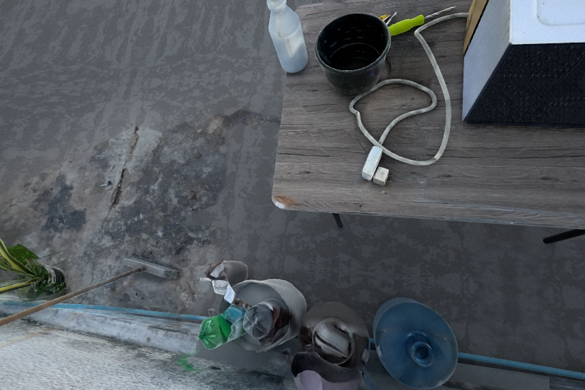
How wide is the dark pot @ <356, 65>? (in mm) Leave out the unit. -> 160
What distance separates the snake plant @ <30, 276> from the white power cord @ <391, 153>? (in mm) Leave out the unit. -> 1810
